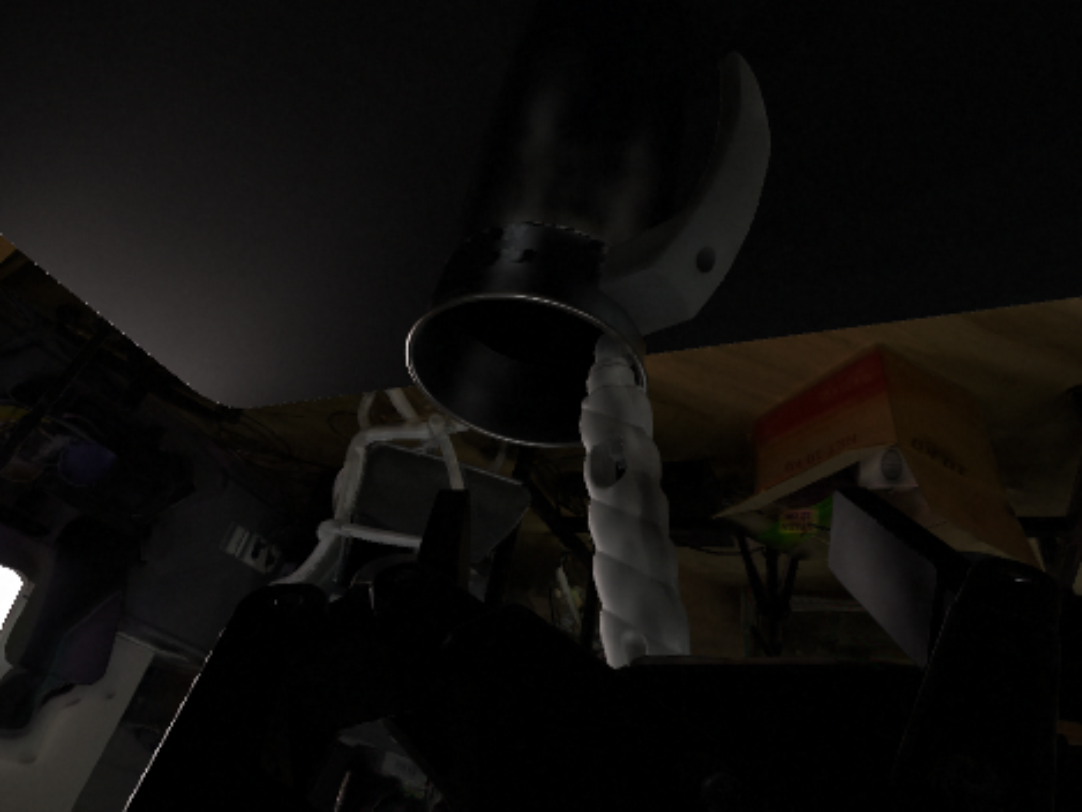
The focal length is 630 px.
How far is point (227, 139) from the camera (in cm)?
45.7
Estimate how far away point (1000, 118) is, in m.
0.333
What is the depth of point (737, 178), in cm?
19.4
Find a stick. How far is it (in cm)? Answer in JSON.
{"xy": [635, 617], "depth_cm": 14.5}
